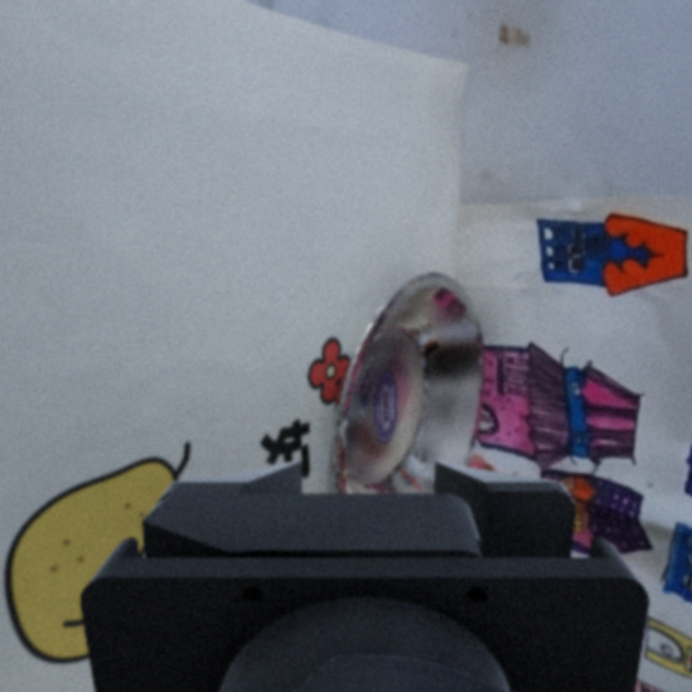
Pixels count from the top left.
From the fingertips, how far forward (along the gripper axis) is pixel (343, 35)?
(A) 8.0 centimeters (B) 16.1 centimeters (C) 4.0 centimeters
A
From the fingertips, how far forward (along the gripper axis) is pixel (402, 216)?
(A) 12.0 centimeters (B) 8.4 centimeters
A
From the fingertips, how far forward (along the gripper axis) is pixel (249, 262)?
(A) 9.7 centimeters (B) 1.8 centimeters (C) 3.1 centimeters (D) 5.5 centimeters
C
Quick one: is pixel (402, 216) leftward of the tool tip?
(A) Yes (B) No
B
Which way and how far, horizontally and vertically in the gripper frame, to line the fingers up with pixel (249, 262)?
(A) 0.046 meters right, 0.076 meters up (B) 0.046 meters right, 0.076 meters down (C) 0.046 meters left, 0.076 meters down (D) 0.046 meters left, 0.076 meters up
D
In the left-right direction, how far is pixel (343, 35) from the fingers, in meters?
0.011 meters left
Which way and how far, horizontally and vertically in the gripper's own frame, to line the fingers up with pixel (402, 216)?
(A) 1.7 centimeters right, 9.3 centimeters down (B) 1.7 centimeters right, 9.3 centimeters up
B
